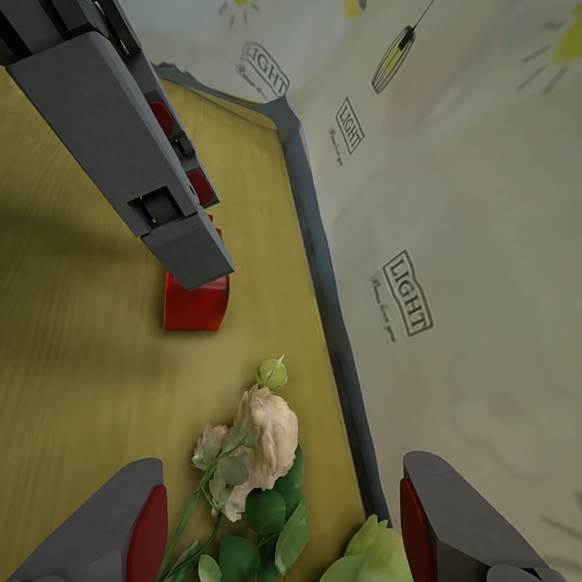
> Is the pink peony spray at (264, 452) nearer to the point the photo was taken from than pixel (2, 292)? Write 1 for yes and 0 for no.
1
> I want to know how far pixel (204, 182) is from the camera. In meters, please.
0.243
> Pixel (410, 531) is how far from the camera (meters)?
0.097
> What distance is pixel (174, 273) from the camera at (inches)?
6.3
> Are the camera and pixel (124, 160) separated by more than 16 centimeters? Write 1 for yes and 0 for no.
0
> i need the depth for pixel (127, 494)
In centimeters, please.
9.9
